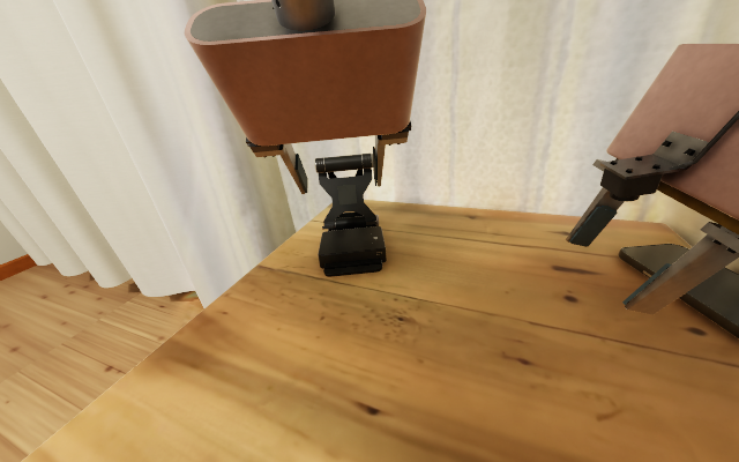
Compared with the spot at 170,302, is the spot at 461,307 farther from the camera?
Answer:
no
Check which of the black folding phone stand at 338,248 and the spot at 730,427 is farther from the camera.
Answer:
the black folding phone stand at 338,248
Identify the one closer to the camera: the spot at 409,363 or the spot at 558,244.
Answer:
the spot at 409,363
Can you tell how far the spot at 700,347 is from the camera?
Answer:
9.2 in
How far away does the spot at 508,329 sit from the point where this was shot?
Answer:
10.5 in
